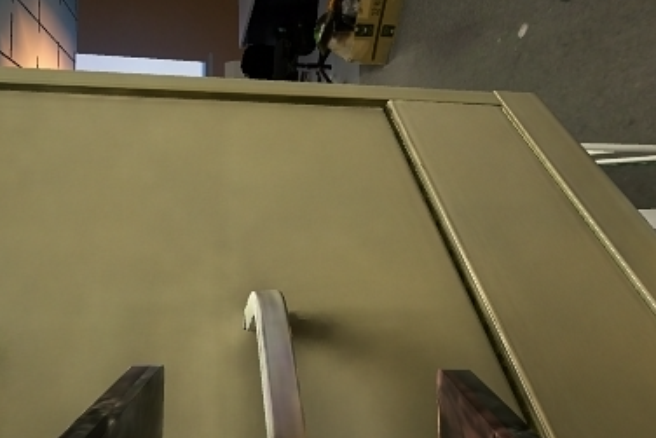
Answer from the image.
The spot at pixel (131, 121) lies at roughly 208 mm from the camera.
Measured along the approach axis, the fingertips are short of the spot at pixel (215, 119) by 118 mm.
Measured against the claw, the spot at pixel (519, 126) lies right.
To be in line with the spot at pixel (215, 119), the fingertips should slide 45 mm to the left.
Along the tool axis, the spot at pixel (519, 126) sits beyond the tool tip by 158 mm.
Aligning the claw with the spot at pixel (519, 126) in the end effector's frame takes 144 mm to the right and 97 mm up.
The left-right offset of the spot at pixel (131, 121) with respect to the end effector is 86 mm to the left.
